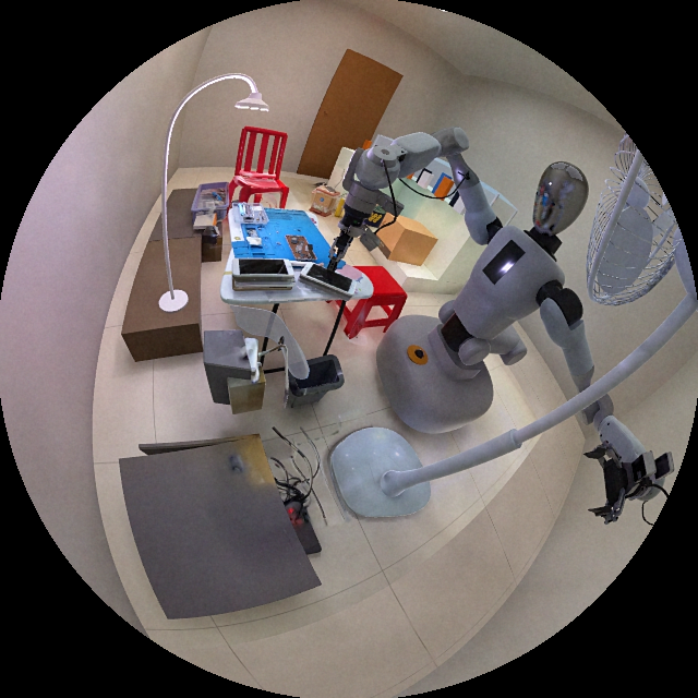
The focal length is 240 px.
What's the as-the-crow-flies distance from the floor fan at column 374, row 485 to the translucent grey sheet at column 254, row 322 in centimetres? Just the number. 65.1
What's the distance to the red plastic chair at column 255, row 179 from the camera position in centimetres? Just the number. 127.2
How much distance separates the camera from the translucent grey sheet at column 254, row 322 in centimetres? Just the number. 57.0
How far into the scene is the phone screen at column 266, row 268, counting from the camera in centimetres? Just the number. 55.5
